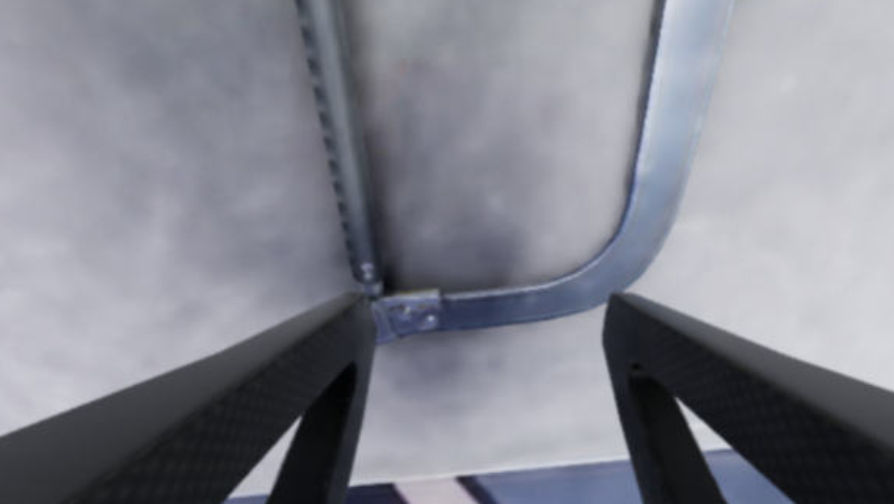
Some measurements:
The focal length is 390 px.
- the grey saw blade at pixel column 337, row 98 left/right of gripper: Left.
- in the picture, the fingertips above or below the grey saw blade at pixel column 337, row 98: Below.
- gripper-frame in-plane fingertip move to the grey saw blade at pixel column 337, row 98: 4 cm to the left, 4 cm up.
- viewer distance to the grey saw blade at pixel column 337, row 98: 10 cm.
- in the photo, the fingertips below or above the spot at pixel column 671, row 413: Above.
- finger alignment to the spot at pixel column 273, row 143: 6 cm to the left, 3 cm up.
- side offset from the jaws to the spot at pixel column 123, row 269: 12 cm to the left.
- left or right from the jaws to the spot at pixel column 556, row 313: Right.
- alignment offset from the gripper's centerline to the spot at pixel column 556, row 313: 3 cm to the right, 3 cm down.
